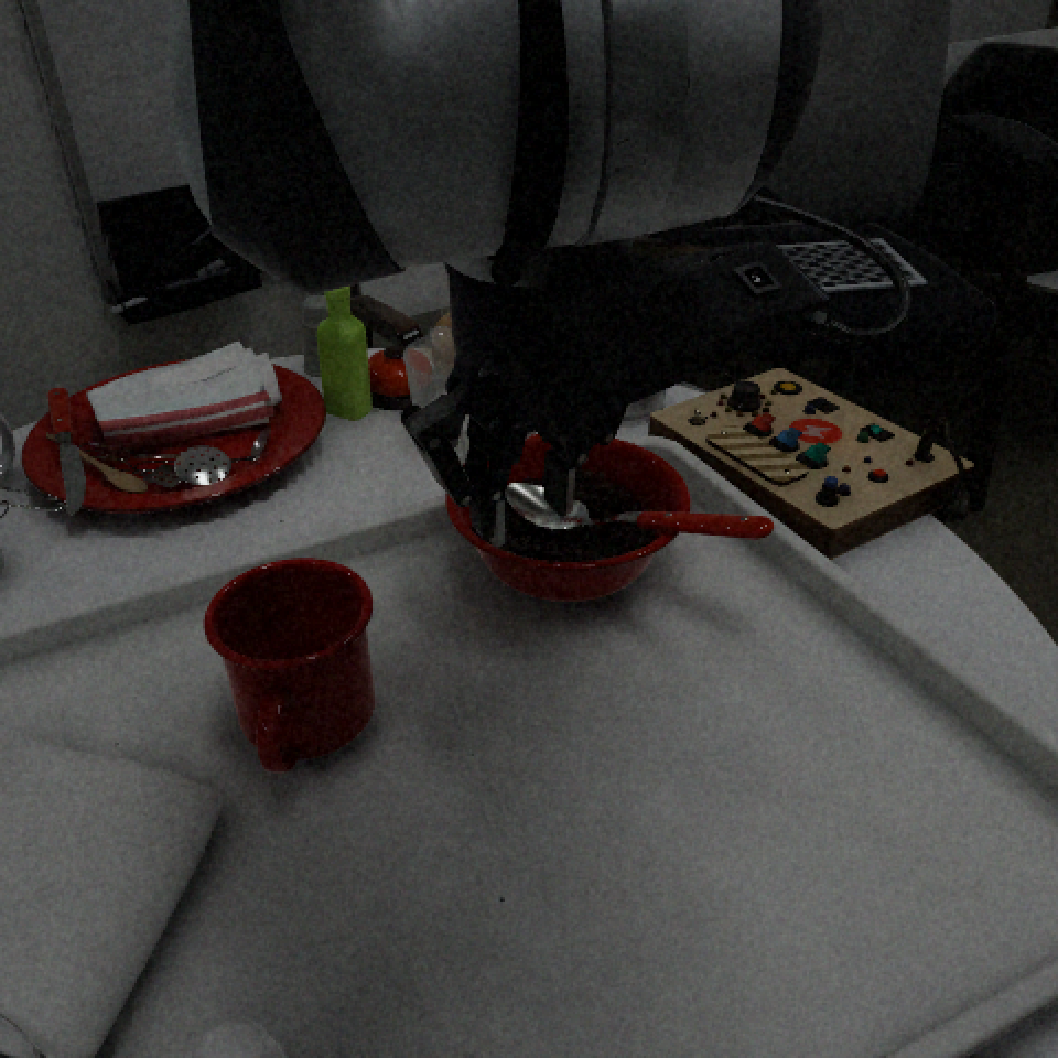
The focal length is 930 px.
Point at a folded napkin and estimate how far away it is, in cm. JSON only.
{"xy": [148, 402], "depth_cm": 80.5}
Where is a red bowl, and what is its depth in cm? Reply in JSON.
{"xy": [622, 567], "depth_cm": 57.8}
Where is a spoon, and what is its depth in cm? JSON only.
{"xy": [721, 525], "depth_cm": 55.3}
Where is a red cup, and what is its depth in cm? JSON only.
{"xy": [287, 664], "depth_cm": 46.9}
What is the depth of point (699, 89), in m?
0.235
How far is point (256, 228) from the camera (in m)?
0.245
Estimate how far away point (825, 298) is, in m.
0.378
